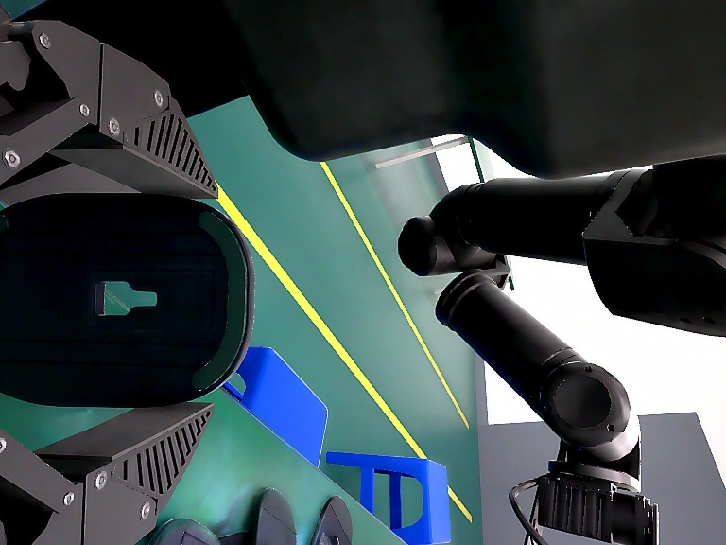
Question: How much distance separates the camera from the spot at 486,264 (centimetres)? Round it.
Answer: It's roughly 61 cm from the lens.

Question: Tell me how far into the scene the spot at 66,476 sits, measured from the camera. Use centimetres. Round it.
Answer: Looks like 12 cm.

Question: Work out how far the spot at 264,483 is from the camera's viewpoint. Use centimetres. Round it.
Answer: Roughly 48 cm.

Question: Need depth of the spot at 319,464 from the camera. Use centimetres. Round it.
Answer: That's 202 cm.

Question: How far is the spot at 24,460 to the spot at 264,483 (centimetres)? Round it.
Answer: roughly 42 cm

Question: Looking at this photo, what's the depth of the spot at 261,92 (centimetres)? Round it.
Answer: It's about 29 cm away.

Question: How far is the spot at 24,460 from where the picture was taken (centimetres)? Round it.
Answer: About 9 cm from the camera.

